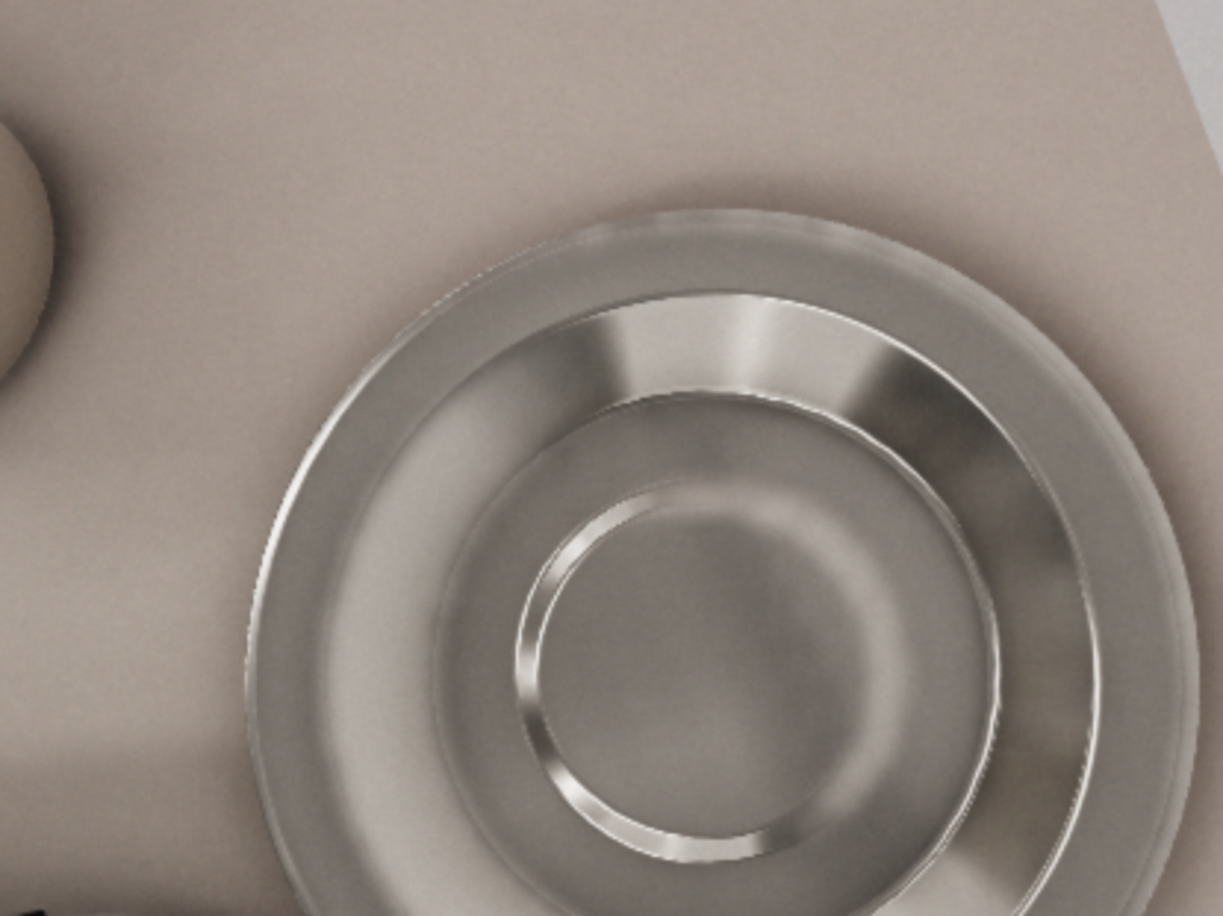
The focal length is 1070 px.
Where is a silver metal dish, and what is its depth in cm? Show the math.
Pixel: (850, 602)
Opposite edges: (244, 686), (1198, 686)
Size in the image = 1198 − 244 = 954 px
Actual size ≈ 13.6 cm
Distance = focal length × actual size / size in the image = 1070 × 13.6 / 954 = 15.3 cm
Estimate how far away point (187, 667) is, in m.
0.179
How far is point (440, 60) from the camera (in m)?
0.185
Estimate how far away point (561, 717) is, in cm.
16.8
